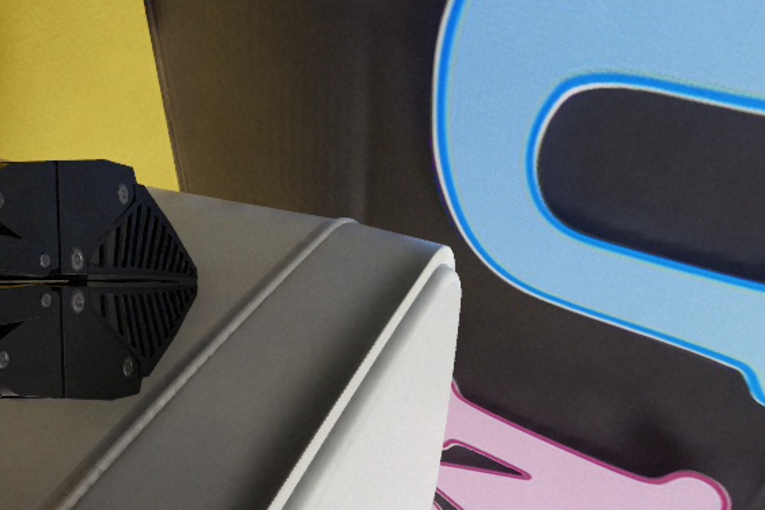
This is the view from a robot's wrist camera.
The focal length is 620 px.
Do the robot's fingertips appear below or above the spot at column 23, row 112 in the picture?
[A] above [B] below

B

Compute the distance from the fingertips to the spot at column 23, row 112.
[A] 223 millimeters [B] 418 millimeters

B

